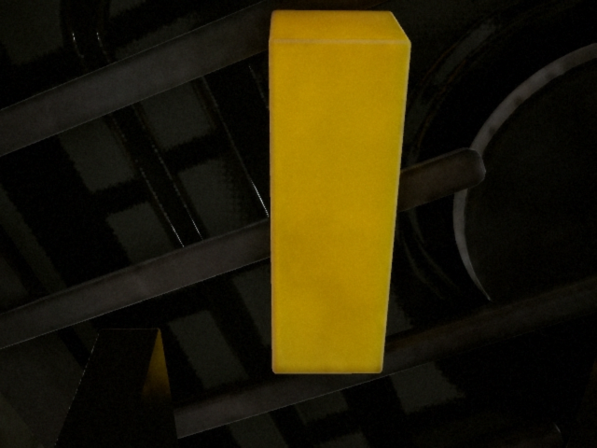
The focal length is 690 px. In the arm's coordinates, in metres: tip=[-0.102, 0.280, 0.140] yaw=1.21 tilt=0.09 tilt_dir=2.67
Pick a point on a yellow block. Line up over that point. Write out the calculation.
Yellow block: pixel (323, 217)
Where the gripper would land: (340, 170)
Offset right in the image ≈ -0.003 m
Offset up in the image ≈ -0.011 m
Image right, in the arm's axes = (cos(yaw), sin(yaw)) = (cos(1.21), sin(1.21)) = (0.353, 0.936)
Image up, in the arm's axes = (-sin(yaw), cos(yaw)) = (-0.936, 0.353)
Move = offset right × image right + offset up × image up = -0.003 × (0.353, 0.936) + (-0.011) × (-0.936, 0.353) = (0.009, -0.007) m
Goal = tip + move = (-0.102, 0.280) + (0.009, -0.007) = (-0.093, 0.273) m
Distance to move = √(0.009² + (-0.007)²) = 0.011 m
Already lined up (within 0.02 m)? 0.011 < 0.02, so yes
